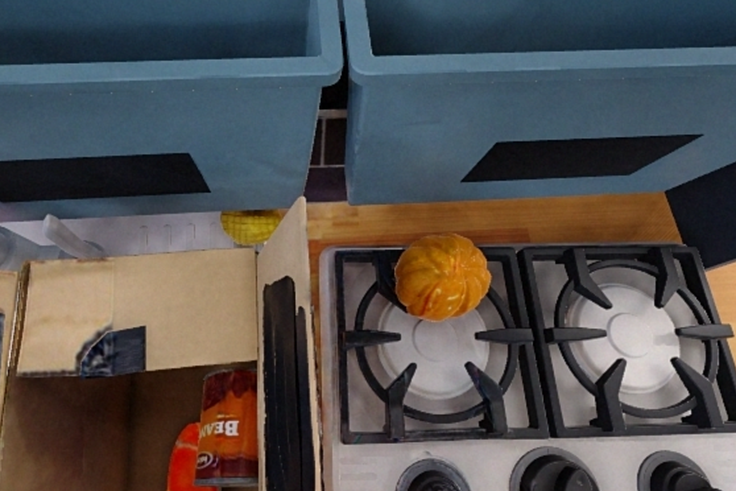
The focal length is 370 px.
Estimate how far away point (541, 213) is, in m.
0.321
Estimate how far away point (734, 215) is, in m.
0.278
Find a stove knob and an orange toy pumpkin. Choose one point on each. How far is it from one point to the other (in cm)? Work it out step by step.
Stove knob: pixel (689, 486), depth ≈ 23.7 cm
Orange toy pumpkin: pixel (453, 259), depth ≈ 22.9 cm
Difference across the image ≈ 21.0 cm
Depth difference = 23.7 - 22.9 = 0.8 cm
Distance = sqrt(difference across the image^2 + depth difference^2) = sqrt(21.0^2 + 0.8^2) = 21.0 cm
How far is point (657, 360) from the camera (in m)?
0.268
